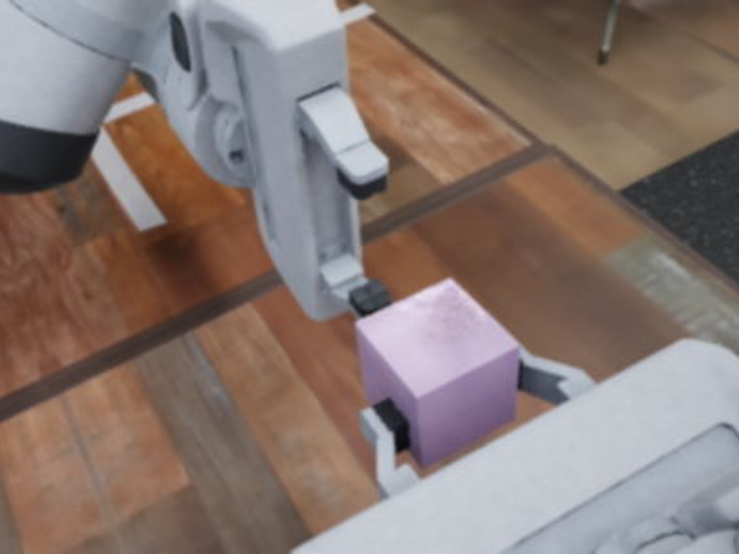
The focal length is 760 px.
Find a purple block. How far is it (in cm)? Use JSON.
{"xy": [416, 370], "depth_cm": 30.3}
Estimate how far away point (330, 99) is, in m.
0.340
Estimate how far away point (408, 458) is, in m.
0.500
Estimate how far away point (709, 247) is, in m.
1.482
